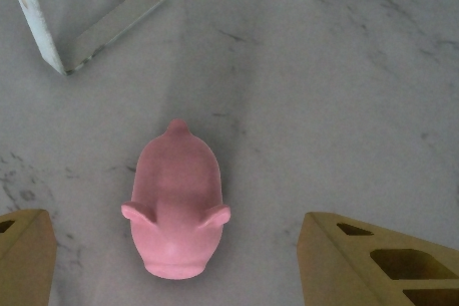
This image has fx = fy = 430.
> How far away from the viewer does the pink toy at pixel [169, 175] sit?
Close to 13.3 cm.
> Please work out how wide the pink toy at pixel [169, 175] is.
3.2 cm
